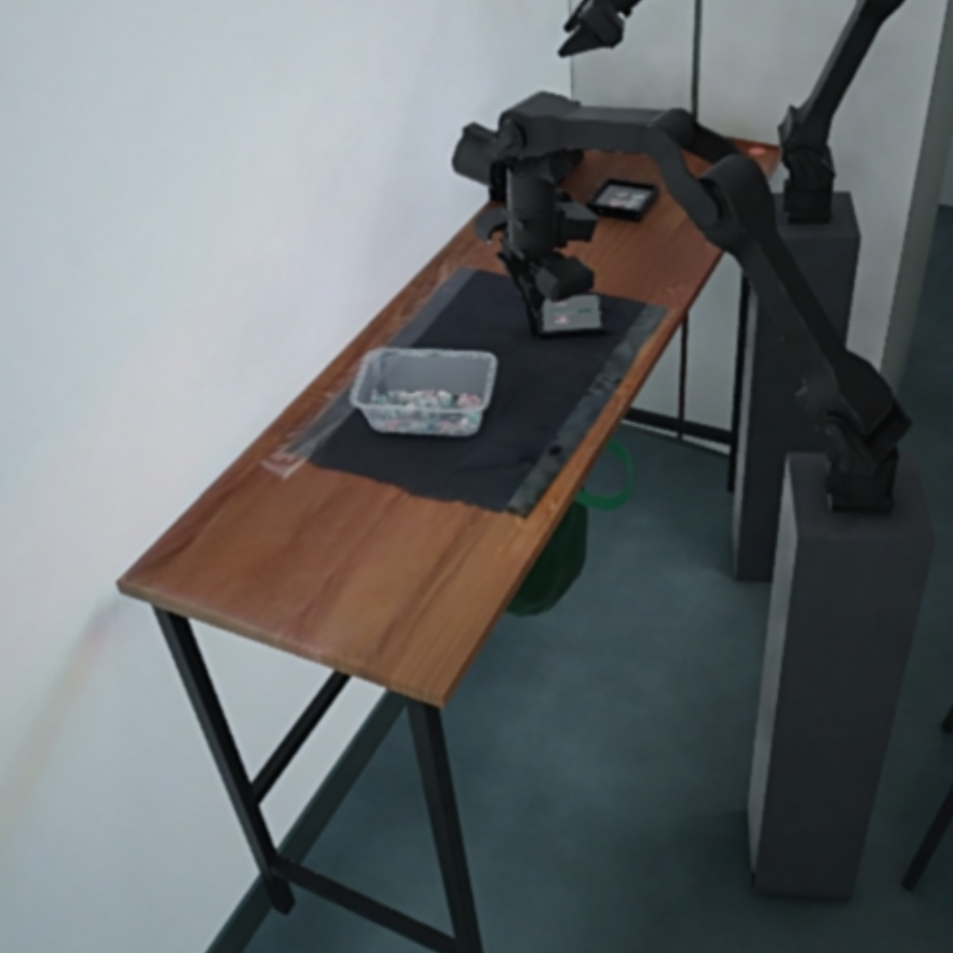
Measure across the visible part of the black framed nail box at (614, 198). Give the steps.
True span ~ 9.7 cm
Opposite edges: (592, 195), (653, 204)
Span in pixels = sqrt((653 - 592)**2 + (204 - 195)**2) = 62 px
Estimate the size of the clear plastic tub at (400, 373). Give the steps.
True span ~ 17.1 cm
Opposite edges: (353, 387), (491, 395)
Span in pixels = sqrt((491 - 353)**2 + (395 - 387)**2) = 138 px
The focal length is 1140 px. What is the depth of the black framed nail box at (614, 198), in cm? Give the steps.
Depth = focal length * true span / span in pixels = 1140 * 9.7 / 62 = 178.4 cm
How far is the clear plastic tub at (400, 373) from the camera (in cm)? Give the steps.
Depth = focal length * true span / span in pixels = 1140 * 17.1 / 138 = 141.3 cm
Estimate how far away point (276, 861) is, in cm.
163.1
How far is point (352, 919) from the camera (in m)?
1.706
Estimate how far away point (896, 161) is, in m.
1.798
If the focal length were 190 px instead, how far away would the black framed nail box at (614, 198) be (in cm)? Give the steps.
Depth = focal length * true span / span in pixels = 190 * 9.7 / 62 = 29.7 cm
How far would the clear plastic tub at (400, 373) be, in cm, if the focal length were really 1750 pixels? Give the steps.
Depth = focal length * true span / span in pixels = 1750 * 17.1 / 138 = 216.8 cm
